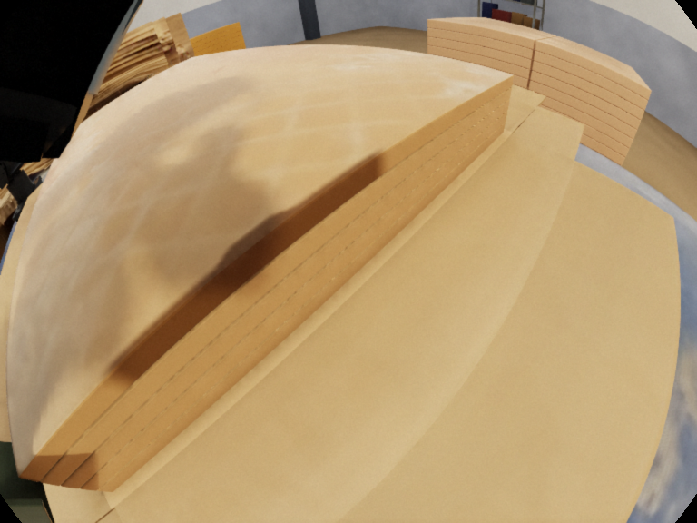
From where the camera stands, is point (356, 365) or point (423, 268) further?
point (423, 268)

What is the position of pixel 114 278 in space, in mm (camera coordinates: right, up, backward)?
(-71, -5, -67)

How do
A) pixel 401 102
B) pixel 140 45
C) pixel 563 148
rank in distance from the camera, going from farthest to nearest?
pixel 140 45 → pixel 563 148 → pixel 401 102

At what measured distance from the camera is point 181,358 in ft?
0.217

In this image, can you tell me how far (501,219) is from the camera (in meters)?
0.124

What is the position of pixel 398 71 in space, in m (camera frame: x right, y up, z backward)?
(0.030, 0.113, -0.144)

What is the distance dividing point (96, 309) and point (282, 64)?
0.704 ft

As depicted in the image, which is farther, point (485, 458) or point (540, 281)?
point (540, 281)

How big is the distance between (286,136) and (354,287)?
64 mm

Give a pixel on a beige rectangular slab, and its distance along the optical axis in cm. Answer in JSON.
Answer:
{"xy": [307, 128], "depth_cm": 10.3}

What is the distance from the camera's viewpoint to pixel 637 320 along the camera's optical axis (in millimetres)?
76

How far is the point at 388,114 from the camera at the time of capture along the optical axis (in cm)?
10.4

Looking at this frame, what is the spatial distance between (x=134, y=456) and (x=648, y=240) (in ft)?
0.849

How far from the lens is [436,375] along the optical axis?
0.085 m

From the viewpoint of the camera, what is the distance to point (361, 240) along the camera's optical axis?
105 millimetres

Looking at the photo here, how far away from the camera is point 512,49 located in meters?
0.983

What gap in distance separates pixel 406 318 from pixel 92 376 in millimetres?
100

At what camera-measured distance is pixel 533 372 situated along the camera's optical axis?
0.078m
